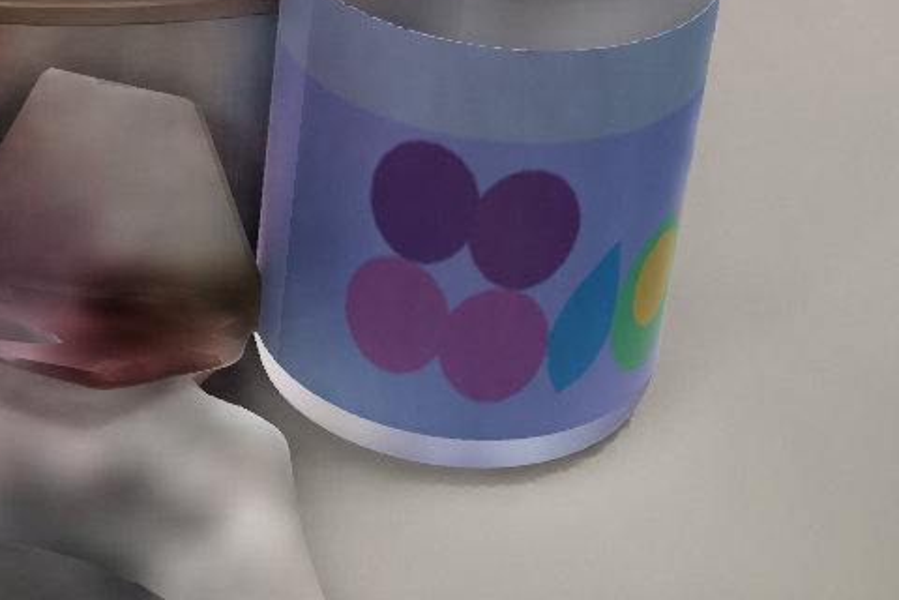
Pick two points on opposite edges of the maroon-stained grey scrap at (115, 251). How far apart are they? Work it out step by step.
True size ≈ 4.4 cm
Edges: (103, 389), (131, 86)
Size in pixels = √((131 - 103)² + (389 - 86)²) = 304 px
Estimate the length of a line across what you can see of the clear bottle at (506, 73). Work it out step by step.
True size ≈ 6.1 cm
Edges: (275, 50), (703, 94)
Size in pixels = √((703 - 275)² + (94 - 50)²) = 430 px
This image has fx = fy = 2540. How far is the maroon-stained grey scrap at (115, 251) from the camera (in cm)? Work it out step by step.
Depth = focal length × true size / size in pixels = 2540 × 4.4 / 304 = 36.8 cm
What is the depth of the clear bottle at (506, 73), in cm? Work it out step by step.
Depth = focal length × true size / size in pixels = 2540 × 6.1 / 430 = 36.0 cm
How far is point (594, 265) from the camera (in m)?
0.358
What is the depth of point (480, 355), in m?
0.361
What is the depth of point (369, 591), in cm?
35.1
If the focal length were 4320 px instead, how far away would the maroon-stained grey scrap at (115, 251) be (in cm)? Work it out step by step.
Depth = focal length × true size / size in pixels = 4320 × 4.4 / 304 = 62.5 cm
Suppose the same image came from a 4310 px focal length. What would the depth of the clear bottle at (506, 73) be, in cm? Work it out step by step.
Depth = focal length × true size / size in pixels = 4310 × 6.1 / 430 = 61.1 cm
